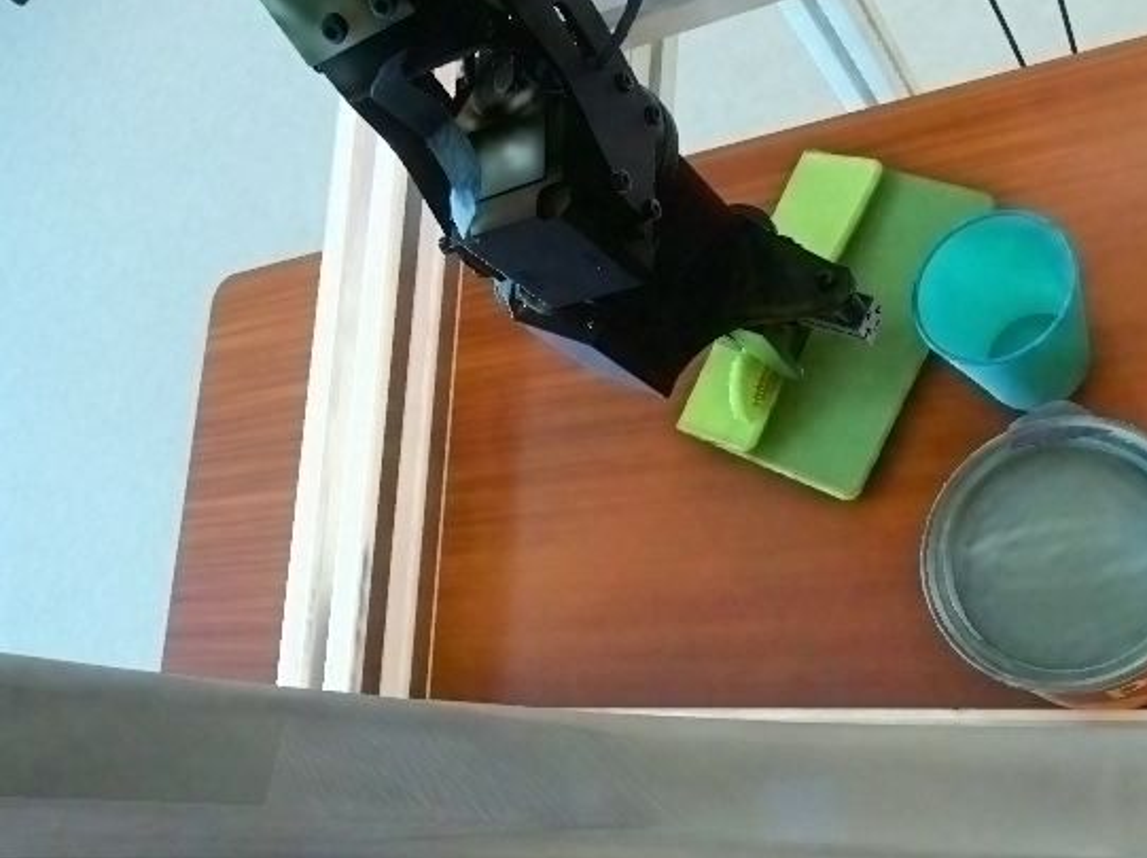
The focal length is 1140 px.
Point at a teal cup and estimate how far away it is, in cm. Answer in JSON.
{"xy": [997, 267], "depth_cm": 30.9}
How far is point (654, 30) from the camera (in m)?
0.417
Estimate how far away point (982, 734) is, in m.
0.237
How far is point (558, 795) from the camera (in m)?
0.238
